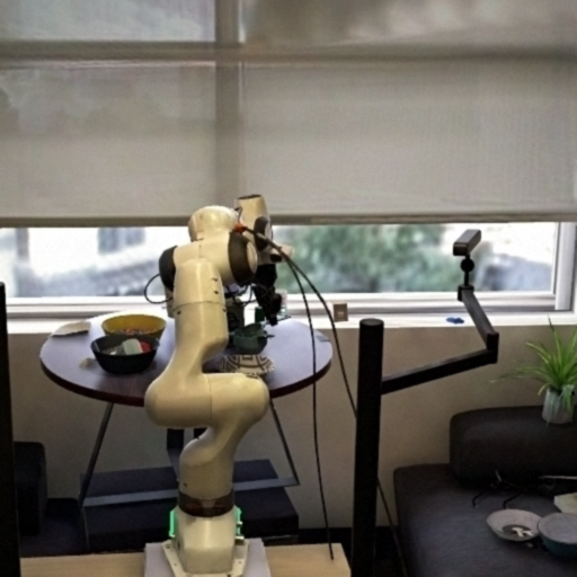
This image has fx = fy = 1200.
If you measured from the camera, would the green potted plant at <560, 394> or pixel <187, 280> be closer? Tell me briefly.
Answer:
It's pixel <187, 280>.
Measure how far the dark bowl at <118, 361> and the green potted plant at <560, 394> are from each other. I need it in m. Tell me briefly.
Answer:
It's about 1.55 metres.
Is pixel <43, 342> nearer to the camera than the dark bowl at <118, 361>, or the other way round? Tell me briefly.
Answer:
The nearer one is the dark bowl at <118, 361>.
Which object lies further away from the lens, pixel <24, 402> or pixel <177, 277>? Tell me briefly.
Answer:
Looks like pixel <24, 402>.
